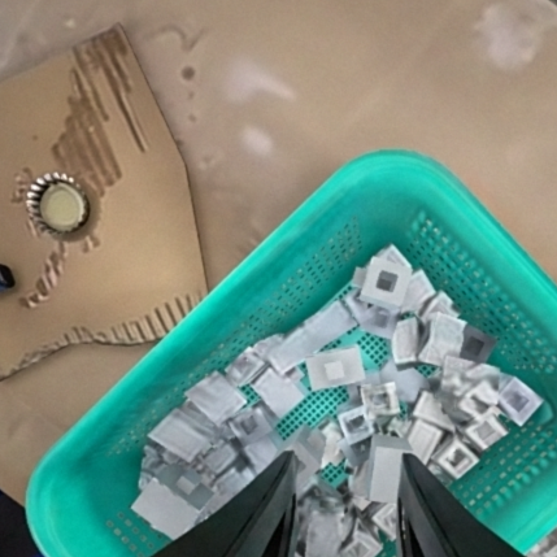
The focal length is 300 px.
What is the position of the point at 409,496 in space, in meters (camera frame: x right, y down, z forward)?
(0.031, 0.052, 0.056)

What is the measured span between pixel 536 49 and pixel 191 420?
0.263m

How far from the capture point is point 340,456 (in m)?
0.136

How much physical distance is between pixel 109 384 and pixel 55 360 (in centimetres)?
3.4

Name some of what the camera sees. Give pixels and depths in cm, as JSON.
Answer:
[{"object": "metal cap", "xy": [52, 204], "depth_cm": 20.9}]

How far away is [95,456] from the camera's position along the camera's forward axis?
13.3 cm

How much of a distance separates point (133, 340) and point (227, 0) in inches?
7.57

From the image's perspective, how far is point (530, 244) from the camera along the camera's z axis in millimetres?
145

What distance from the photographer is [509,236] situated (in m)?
0.099

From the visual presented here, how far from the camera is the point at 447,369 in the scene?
0.115 metres

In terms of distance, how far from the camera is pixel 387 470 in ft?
0.348

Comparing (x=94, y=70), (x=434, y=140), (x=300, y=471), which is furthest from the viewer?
(x=94, y=70)

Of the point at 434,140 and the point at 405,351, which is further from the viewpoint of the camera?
the point at 434,140

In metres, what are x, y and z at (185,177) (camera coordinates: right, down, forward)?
(-0.042, -0.047, 0.196)

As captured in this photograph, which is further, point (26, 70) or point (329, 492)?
point (26, 70)

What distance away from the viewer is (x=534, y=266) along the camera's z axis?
0.094 m

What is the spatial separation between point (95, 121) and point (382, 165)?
0.168 metres

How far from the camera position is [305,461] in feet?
0.370
